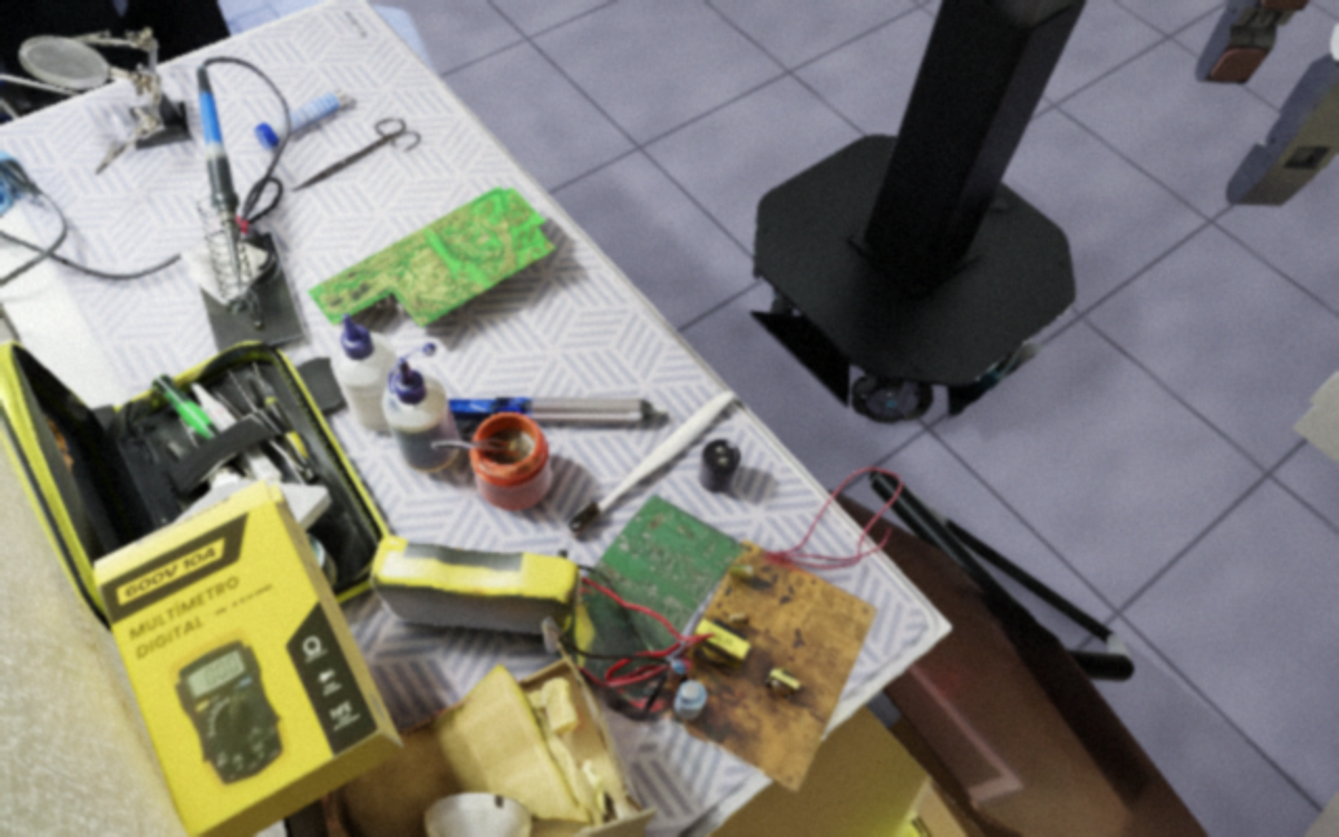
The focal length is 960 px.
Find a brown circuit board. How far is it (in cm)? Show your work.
Pixel: (762, 706)
Opposite edges: (721, 750), (813, 574)
Apparent size = √((813 − 721)² + (750 − 574)²) = 199 px
Actual size ≈ 16.1 cm
Distance from the camera = focal length × actual size ÷ apparent size = 960 × 16.1 ÷ 199 = 77.7 cm
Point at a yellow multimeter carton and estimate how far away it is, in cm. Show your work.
Pixel: (224, 641)
Opposite edges: (172, 523), (303, 807)
Apparent size = √((303 − 172)² + (807 − 523)²) = 313 px
Actual size ≈ 19.2 cm
Distance from the camera = focal length × actual size ÷ apparent size = 960 × 19.2 ÷ 313 = 58.9 cm
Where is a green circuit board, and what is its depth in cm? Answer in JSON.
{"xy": [452, 266], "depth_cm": 89.5}
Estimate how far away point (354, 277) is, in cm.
88.7
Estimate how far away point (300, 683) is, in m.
0.549
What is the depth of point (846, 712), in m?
0.741
